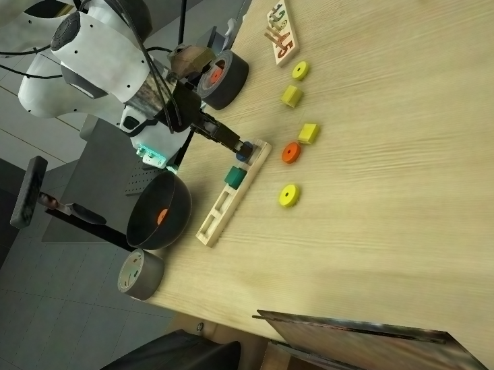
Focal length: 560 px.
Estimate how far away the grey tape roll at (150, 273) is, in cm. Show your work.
Physical size ~ 9.1 cm
Edge pixels: (132, 296), (150, 252)
Size in pixels = sqrt((150 - 132)**2 + (296 - 252)**2) = 48 px
Distance = focal length * physical size / size in pixels = 560 * 9.1 / 48 = 106.2 cm
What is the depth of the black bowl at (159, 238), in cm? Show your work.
Physical size ~ 15.6 cm
Edge pixels: (143, 249), (179, 177)
Size in pixels = sqrt((179 - 143)**2 + (249 - 177)**2) = 80 px
Distance = focal length * physical size / size in pixels = 560 * 15.6 / 80 = 109.2 cm
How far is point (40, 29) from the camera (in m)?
1.22
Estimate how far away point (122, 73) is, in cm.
84.3
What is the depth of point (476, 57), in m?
0.72
